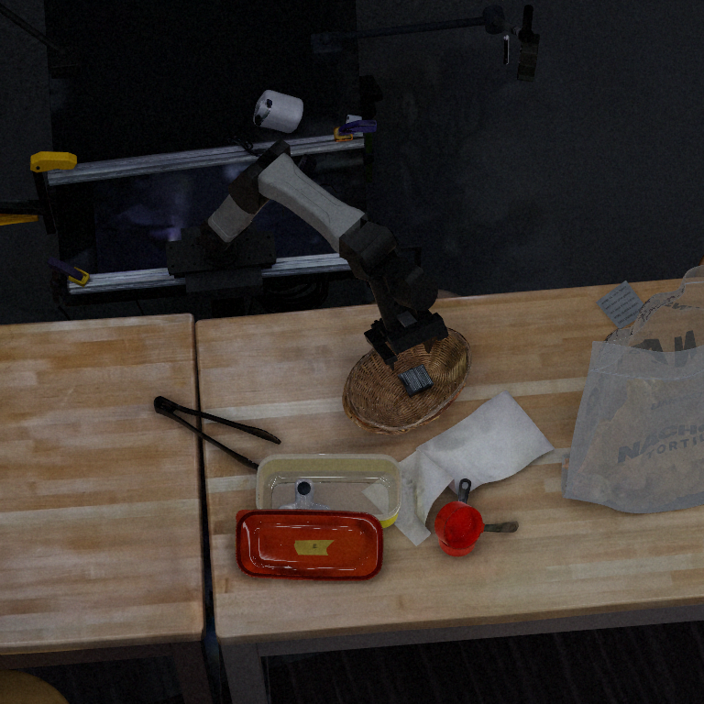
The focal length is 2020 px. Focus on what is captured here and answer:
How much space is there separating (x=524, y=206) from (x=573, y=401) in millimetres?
1421

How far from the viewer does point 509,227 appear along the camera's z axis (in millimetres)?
4755

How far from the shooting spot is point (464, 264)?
4705 mm

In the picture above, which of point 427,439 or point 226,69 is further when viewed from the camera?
point 226,69

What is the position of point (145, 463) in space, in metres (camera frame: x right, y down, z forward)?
(-0.347, 0.187, 3.381)

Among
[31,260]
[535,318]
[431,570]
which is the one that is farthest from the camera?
[31,260]

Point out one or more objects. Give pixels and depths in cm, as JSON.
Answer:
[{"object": "small black box", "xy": [417, 375], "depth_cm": 340.2}, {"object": "white sheet", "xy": [501, 431], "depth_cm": 340.0}, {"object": "red measuring cup", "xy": [453, 525], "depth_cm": 326.8}]

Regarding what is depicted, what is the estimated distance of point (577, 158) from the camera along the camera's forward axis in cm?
485.4

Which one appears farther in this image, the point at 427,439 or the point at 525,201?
the point at 525,201

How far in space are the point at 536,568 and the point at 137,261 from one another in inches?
39.65

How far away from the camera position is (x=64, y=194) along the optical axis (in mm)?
3877

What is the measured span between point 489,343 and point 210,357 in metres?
0.482

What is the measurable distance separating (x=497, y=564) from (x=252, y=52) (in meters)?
1.286

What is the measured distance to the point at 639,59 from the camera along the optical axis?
5.002m

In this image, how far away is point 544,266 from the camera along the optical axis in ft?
15.420

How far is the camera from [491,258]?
4.712 m

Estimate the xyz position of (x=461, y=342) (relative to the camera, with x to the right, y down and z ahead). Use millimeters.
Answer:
(184, -16, 3395)

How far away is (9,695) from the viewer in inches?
138.12
